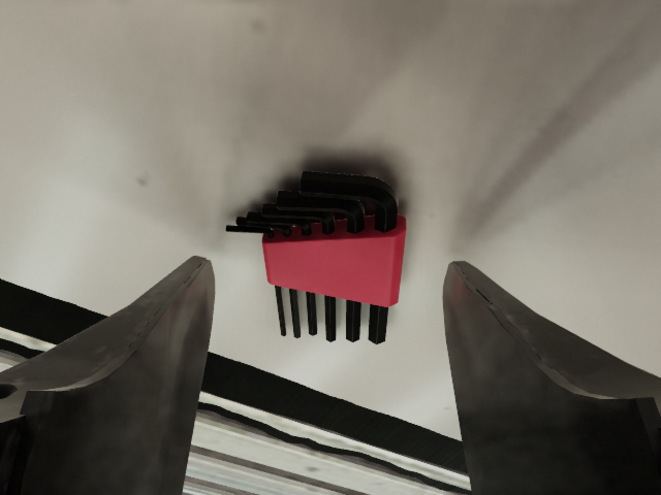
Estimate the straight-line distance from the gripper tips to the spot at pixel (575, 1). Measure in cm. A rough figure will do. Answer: 7 cm
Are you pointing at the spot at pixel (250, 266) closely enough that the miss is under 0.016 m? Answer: No
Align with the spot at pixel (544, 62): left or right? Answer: Right
